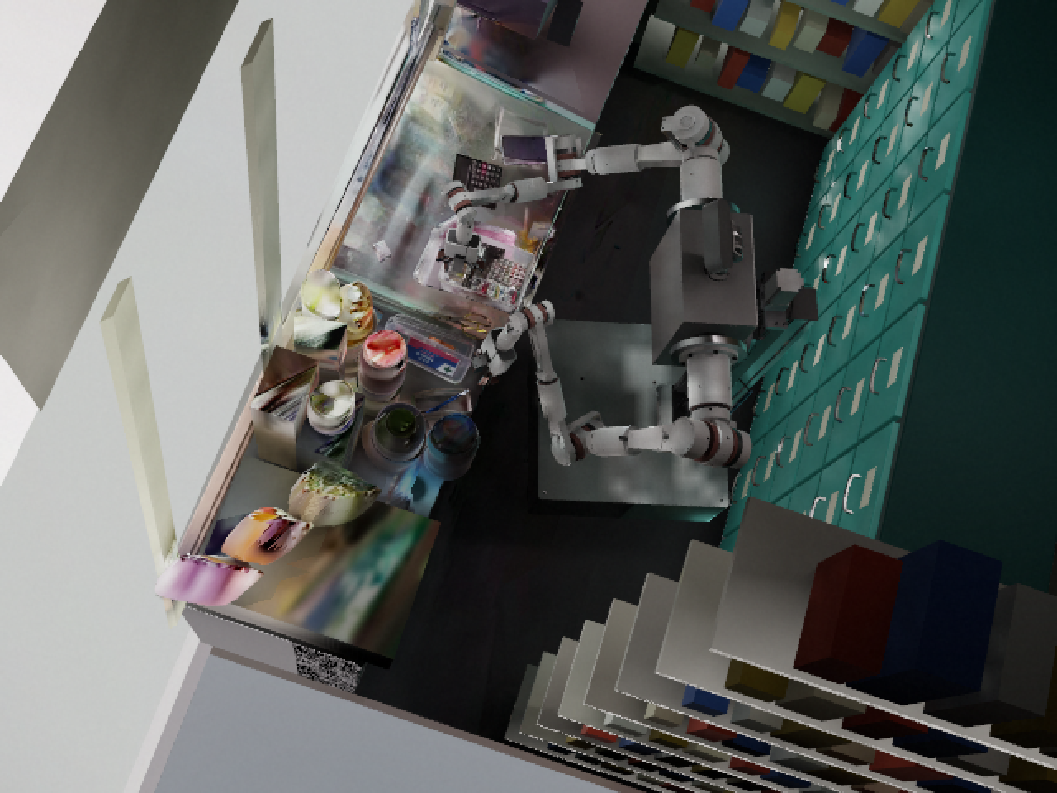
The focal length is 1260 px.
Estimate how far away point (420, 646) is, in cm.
379.6
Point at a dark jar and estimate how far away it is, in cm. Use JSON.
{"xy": [408, 430], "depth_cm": 297.1}
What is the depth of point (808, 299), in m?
2.937
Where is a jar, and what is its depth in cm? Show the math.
Location: (327, 403)
Edges: (307, 408), (355, 408)
Size in the image = 355 - 307 = 48 px
Real size ≈ 10.6 cm
Depth = focal length * real size / size in the image = 1260 * 10.6 / 48 = 278.2 cm
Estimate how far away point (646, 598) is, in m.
2.274
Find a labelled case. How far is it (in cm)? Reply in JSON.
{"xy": [453, 360], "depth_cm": 328.0}
